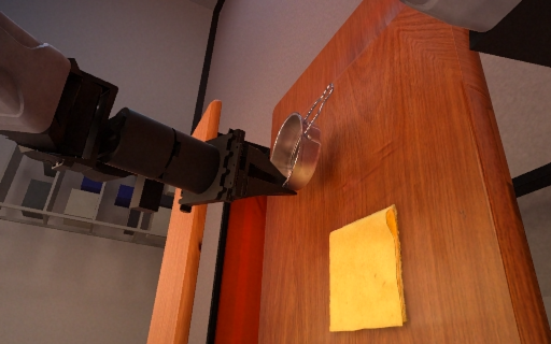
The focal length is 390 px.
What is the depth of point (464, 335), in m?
0.262
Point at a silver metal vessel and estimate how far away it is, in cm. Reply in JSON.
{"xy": [299, 160], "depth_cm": 42.9}
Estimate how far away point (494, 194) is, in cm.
27.2
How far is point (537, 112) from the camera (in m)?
0.926
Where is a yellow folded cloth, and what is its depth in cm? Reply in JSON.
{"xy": [366, 264], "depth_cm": 36.5}
